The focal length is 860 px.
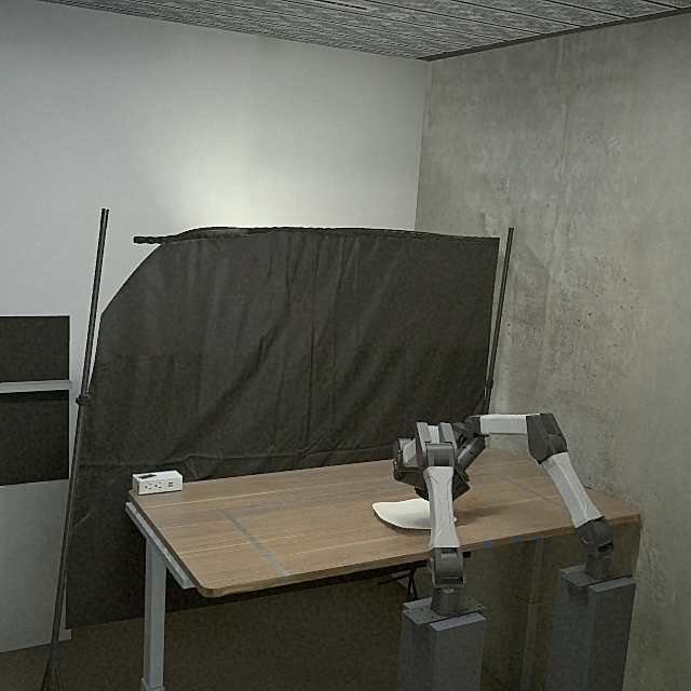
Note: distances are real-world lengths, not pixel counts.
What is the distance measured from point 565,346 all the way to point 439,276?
0.516m

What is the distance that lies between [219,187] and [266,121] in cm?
33.6

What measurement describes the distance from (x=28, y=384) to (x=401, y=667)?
181.5cm

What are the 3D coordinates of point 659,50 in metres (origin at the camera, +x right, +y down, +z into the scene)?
(0.977, -0.920, 2.672)

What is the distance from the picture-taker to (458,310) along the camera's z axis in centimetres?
322.1

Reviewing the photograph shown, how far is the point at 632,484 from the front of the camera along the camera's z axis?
281.1cm

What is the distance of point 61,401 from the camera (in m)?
3.282

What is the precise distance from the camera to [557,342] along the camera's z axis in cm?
311.2

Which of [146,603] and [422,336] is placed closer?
[146,603]

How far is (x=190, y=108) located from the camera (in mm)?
3353

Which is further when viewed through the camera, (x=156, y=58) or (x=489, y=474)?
(x=156, y=58)

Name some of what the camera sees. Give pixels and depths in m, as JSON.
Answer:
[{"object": "white power outlet box", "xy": [172, 484], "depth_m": 2.672}]

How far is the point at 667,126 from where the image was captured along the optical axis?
2652 millimetres

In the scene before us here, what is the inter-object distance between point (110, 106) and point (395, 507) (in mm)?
1826

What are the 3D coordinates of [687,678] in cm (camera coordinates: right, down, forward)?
(104.8, 102.1, 262.9)

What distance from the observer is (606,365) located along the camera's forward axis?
2.903m

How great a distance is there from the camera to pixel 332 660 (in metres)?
3.395

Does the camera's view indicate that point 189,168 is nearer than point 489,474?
No
